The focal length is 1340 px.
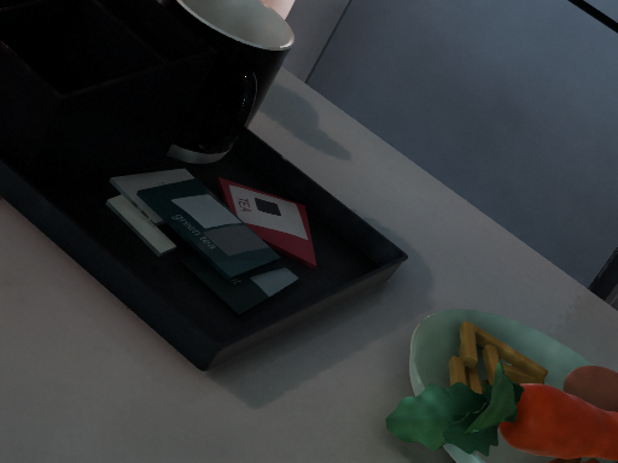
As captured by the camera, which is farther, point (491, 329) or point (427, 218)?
point (427, 218)

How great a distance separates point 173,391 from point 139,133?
20.1 centimetres

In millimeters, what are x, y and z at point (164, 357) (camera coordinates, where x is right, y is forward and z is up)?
(-78, 725, -68)

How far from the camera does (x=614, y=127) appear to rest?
84.78 inches

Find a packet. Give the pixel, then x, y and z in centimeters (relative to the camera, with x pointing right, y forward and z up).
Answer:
(141, 222), at (-10.1, 81.1, 0.5)

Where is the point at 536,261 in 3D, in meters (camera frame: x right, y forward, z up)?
(0.181, 1.071, -0.024)

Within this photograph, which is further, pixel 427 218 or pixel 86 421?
pixel 427 218

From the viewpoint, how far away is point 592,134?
7.129 feet

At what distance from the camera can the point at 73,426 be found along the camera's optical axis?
64.4cm

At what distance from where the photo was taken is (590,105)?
7.094 ft

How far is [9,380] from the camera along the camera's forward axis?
64.9 cm

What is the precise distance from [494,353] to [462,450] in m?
0.131

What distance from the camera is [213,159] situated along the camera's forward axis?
3.024 ft

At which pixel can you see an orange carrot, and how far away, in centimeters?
(438, 423), 74.5 centimeters

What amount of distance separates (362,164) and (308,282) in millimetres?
226

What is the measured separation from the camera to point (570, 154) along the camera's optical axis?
2.197m

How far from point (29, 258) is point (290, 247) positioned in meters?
0.197

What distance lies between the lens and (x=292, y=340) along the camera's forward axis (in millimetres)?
801

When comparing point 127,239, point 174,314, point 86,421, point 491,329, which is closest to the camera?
point 86,421
